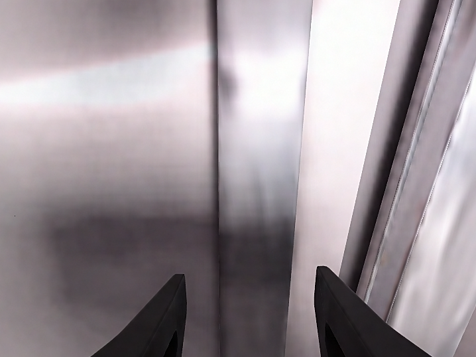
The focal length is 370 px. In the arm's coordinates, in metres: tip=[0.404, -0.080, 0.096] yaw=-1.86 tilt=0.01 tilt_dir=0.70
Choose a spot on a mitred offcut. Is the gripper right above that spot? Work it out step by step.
Mitred offcut: pixel (259, 186)
Going straight down, the gripper lands at: (250, 267)
Error right in the picture ≈ 0.003 m
Error up in the picture ≈ 0.030 m
Picture right, in the arm's axes = (cos(yaw), sin(yaw)) = (cos(-1.86), sin(-1.86)) = (-0.285, -0.958)
Picture up, in the arm's axes = (-sin(yaw), cos(yaw)) = (0.958, -0.285)
Move = error right × picture right + error up × picture up = 0.003 × (-0.285, -0.958) + 0.030 × (0.958, -0.285) = (0.028, -0.011) m
Target = tip + move = (0.404, -0.080) + (0.028, -0.011) = (0.432, -0.091) m
Length of the move = √(0.028² + (-0.011)²) = 0.030 m
Lined up (within 0.02 m)? 0.030 ≥ 0.02, so no
